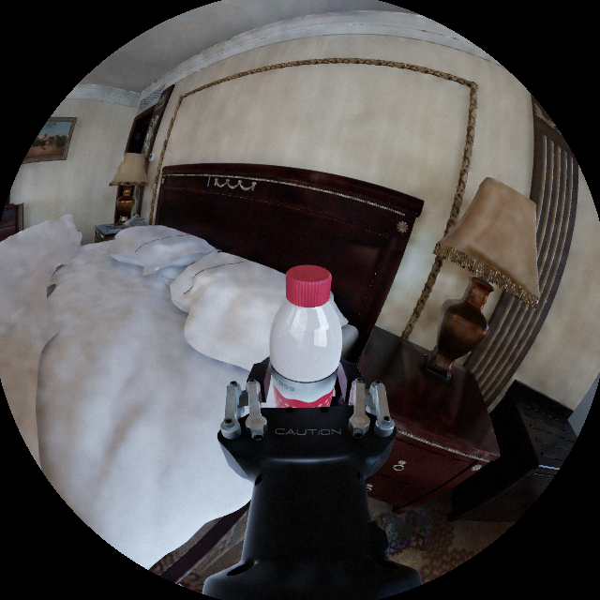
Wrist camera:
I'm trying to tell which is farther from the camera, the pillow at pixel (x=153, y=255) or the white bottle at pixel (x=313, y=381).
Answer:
the pillow
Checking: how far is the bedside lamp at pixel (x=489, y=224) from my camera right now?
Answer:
about 44.4 cm
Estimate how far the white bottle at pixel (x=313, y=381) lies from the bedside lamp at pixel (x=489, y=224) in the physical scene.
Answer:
about 70.5 cm
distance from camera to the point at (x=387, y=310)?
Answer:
about 94.2 cm
